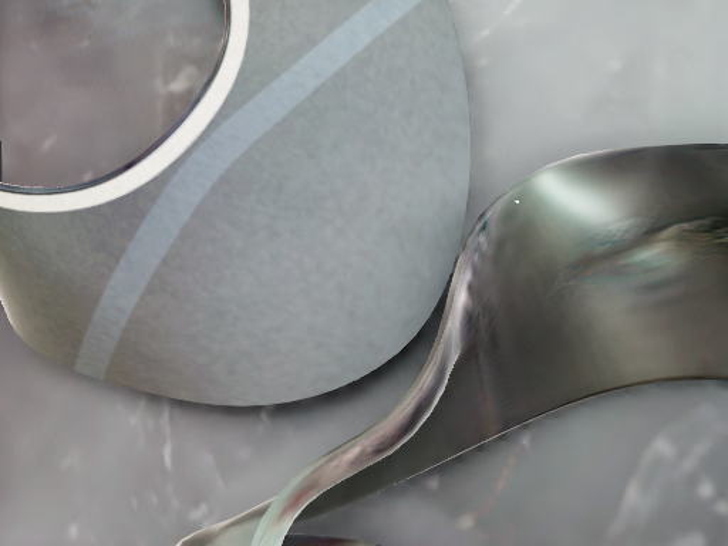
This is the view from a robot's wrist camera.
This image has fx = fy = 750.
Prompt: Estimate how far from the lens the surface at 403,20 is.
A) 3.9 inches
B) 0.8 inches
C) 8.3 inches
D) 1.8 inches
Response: C

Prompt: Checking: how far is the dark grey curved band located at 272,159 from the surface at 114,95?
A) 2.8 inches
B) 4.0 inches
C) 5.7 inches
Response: A

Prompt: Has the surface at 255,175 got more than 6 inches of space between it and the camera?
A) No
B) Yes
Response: B

